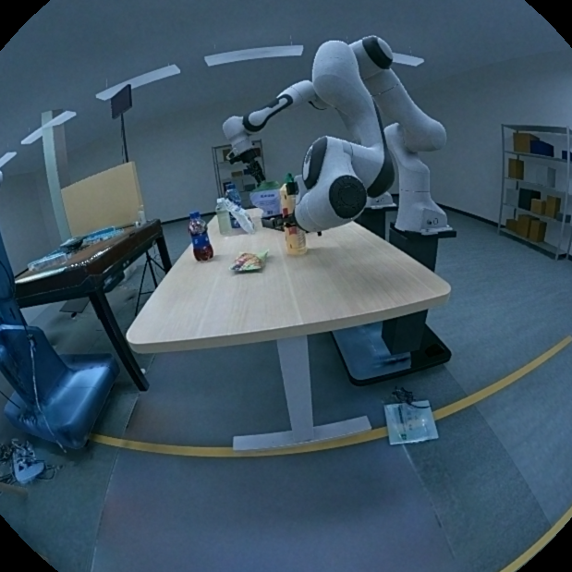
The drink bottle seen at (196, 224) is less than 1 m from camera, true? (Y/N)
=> Y.
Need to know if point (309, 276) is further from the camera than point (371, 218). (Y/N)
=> N.
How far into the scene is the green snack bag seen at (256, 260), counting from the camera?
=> From the lens, the green snack bag seen at (256, 260) is about 0.669 m away.
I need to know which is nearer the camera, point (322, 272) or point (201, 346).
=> Of point (322, 272) and point (201, 346), the lower depth value goes to point (201, 346).
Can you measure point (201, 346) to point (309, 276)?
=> The actual distance between point (201, 346) and point (309, 276) is close to 0.290 m.
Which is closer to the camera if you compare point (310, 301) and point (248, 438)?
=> From the camera's viewpoint, the closer of point (310, 301) and point (248, 438) is point (310, 301).
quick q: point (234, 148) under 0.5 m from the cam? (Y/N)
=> N.
